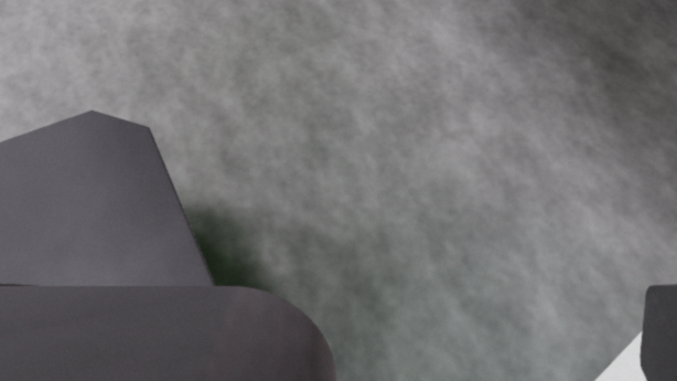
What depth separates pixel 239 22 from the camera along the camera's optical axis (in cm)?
140.8

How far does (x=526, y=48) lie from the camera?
136.9cm

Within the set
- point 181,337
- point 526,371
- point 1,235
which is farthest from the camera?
point 526,371

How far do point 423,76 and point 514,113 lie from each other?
0.18 m

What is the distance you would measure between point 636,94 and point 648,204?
23.3 cm

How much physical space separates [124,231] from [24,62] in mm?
640

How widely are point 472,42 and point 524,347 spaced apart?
59.9 cm

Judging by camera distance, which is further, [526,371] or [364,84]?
[364,84]

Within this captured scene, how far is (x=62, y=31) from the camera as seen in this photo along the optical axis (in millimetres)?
1399

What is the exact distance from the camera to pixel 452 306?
1094 millimetres

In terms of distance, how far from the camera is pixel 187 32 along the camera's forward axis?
1395 mm

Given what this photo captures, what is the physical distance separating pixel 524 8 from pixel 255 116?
57.6cm

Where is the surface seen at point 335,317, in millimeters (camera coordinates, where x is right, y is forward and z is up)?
(-4, 1086, -189)

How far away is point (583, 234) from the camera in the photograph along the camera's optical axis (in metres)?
1.16

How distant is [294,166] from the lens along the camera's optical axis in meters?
1.23

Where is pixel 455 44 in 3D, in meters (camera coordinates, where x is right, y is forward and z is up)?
(0.222, 1.374, 0.275)

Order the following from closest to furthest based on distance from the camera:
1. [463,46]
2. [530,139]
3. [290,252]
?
[290,252]
[530,139]
[463,46]

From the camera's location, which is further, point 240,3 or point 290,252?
point 240,3

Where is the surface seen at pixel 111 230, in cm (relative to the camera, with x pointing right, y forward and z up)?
(-27.7, 88.8, -4.8)

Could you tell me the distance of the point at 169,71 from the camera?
1344 mm

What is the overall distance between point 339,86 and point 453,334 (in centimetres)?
50.1

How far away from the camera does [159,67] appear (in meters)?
1.35
